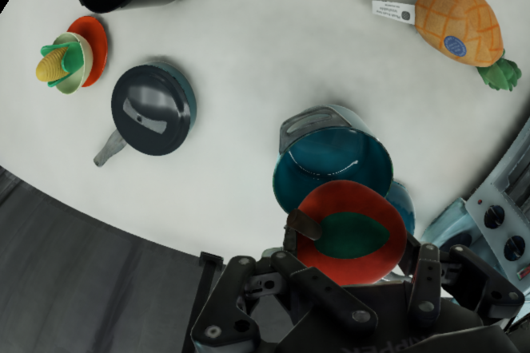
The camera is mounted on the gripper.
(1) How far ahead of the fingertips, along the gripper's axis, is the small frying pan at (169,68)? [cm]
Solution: 7.3 cm
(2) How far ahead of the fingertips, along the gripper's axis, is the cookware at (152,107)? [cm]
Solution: 6.8 cm
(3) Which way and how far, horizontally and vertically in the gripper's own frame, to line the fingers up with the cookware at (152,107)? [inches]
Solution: 7.5 in to the left; 4.1 in up
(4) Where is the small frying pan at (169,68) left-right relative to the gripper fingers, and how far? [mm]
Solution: 170 mm to the left
